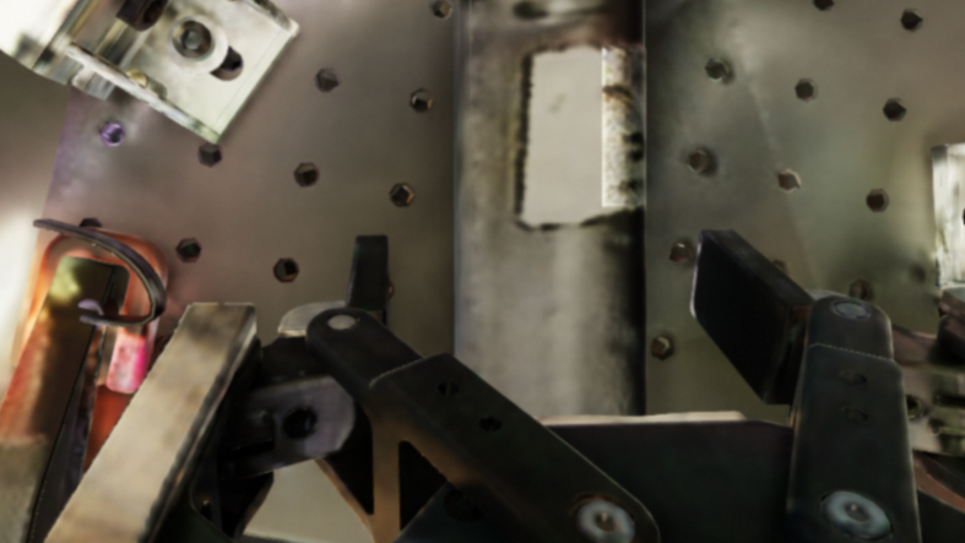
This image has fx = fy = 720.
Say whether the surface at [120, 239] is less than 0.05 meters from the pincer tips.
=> No.
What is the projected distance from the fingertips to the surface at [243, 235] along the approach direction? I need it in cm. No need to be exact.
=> Approximately 2 centimeters.
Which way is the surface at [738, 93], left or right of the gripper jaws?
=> Right.
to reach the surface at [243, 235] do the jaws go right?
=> No.
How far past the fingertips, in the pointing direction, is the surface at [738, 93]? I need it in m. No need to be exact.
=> Approximately 0.03 meters.
